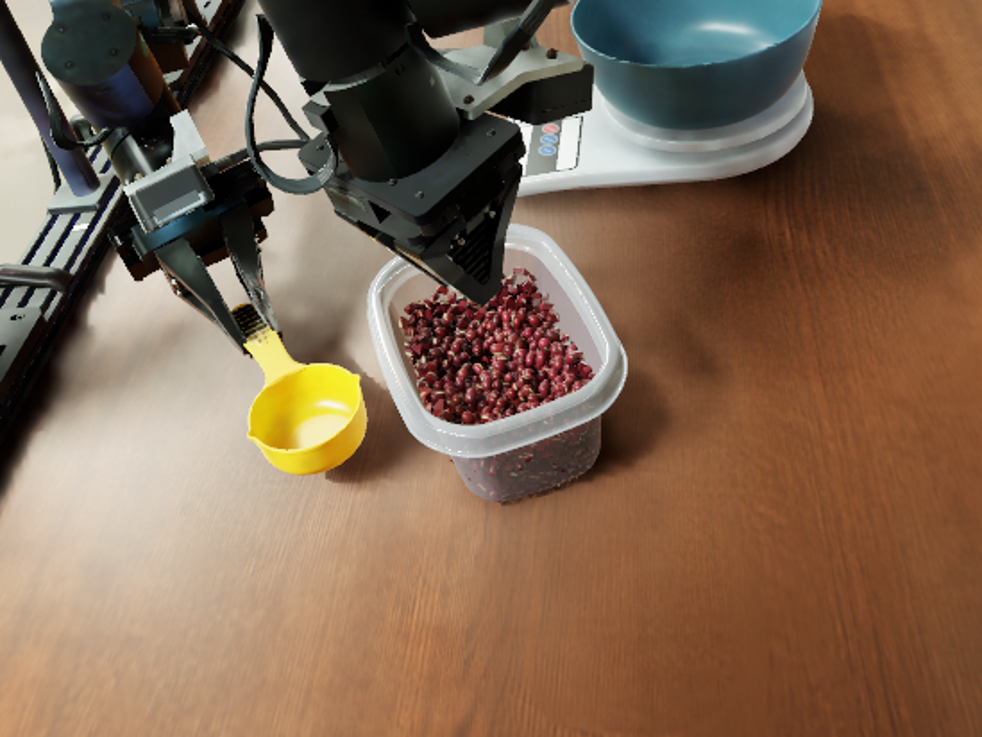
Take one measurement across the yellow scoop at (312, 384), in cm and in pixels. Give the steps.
True size ≈ 5.8 cm
Opposite edges: (259, 391), (359, 378)
Size in the image = √((359 - 259)² + (391 - 378)²) = 101 px
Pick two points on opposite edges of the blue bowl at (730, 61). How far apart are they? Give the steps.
True size ≈ 16.2 cm
Opposite edges: (574, 39), (813, 39)
Size in the image = 813 - 574 = 239 px
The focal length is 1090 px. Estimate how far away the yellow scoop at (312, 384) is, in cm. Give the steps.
Depth = focal length × true size / size in the image = 1090 × 5.8 / 101 = 62.6 cm
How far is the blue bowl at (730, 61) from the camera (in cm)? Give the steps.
Depth = focal length × true size / size in the image = 1090 × 16.2 / 239 = 73.9 cm
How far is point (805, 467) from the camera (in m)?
0.556
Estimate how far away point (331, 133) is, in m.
0.469
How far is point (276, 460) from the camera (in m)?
0.583
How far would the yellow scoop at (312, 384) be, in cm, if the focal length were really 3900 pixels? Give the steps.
Depth = focal length × true size / size in the image = 3900 × 5.8 / 101 = 224.0 cm
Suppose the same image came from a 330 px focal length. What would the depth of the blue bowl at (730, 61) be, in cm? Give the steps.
Depth = focal length × true size / size in the image = 330 × 16.2 / 239 = 22.4 cm
